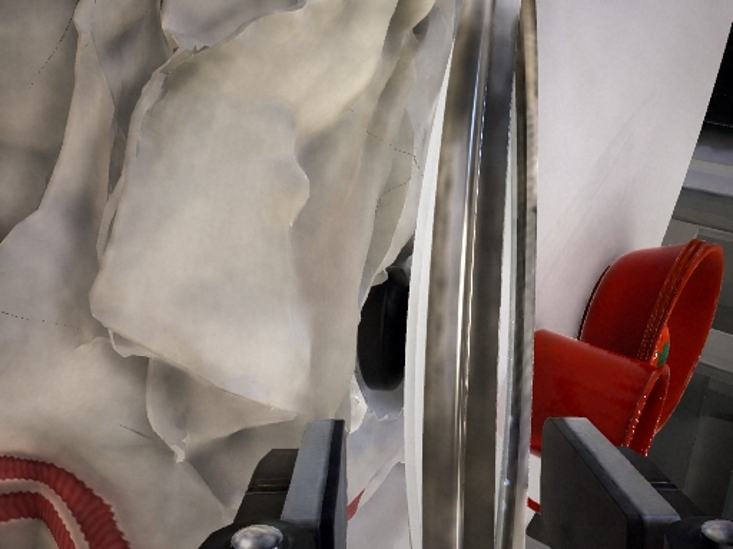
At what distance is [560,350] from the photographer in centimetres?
41.0

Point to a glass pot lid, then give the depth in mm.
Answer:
(465, 289), 114 mm

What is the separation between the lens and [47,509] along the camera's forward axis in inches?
6.16

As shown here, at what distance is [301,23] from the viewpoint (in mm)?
117

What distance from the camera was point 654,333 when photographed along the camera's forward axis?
18.18 inches

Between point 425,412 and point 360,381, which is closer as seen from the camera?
point 425,412

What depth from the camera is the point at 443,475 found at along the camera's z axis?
11.3 cm

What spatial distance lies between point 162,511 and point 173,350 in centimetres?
5.1

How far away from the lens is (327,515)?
80 mm

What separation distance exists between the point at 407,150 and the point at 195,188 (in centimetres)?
7.6

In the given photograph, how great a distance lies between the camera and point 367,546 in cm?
32.5

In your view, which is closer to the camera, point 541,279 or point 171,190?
point 171,190

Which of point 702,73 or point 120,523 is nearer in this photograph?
point 120,523

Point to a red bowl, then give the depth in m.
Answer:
(630,305), 0.483 m

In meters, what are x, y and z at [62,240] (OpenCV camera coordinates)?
(-0.056, -0.006, 0.122)

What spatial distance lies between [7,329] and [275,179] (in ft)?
0.18

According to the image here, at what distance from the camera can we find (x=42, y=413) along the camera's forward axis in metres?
0.14

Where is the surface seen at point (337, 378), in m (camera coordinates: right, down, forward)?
(-0.007, 0.025, 0.159)

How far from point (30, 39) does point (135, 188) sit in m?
0.03
